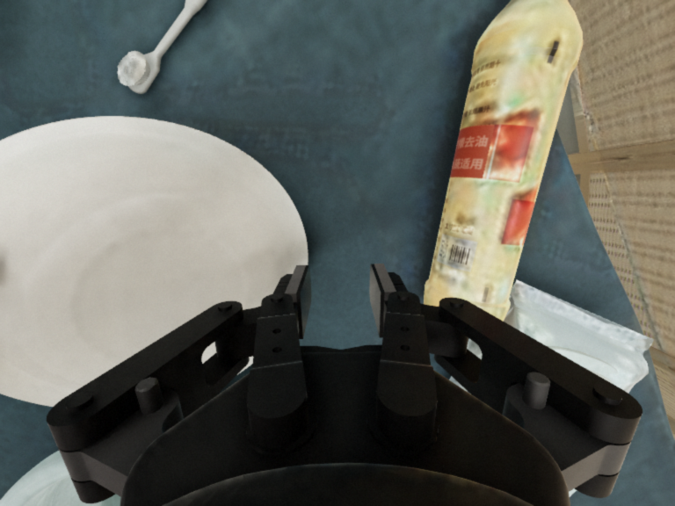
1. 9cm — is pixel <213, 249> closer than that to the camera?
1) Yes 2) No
2
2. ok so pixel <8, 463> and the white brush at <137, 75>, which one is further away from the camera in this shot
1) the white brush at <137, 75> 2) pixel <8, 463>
2
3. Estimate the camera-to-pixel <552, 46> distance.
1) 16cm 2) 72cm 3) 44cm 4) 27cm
1
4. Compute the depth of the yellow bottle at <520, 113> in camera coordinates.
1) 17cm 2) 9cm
1
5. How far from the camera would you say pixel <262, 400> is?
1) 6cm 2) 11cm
1
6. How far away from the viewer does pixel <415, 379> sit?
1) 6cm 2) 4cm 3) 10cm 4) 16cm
1
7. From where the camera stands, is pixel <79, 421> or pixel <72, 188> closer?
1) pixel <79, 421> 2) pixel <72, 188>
1
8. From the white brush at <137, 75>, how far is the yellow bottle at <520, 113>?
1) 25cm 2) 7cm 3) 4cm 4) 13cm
1
